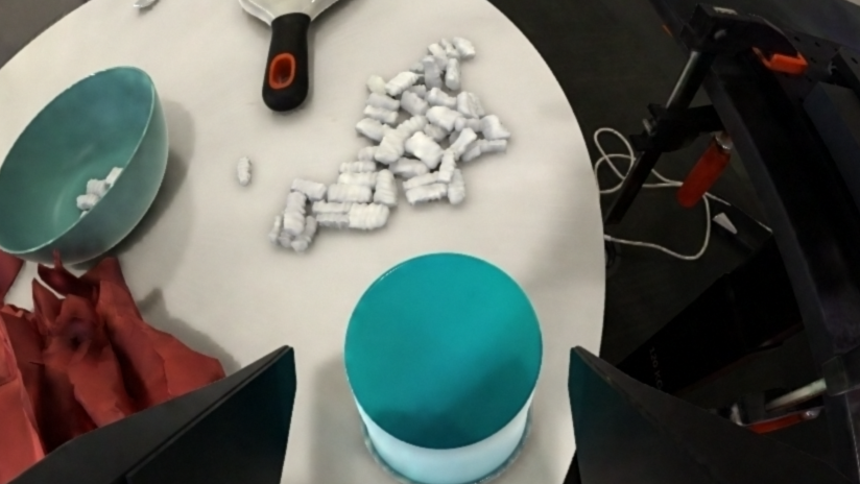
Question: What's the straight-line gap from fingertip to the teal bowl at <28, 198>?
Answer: ~39.5 cm

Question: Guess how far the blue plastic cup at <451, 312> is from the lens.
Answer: ~14.6 cm

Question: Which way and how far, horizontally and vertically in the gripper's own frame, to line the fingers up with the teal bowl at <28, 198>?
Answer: left: 34.8 cm, up: 7.4 cm

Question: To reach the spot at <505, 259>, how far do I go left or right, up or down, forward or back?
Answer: right: 4.0 cm, up: 1.3 cm, forward: 16.8 cm

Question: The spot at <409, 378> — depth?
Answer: ~13.8 cm

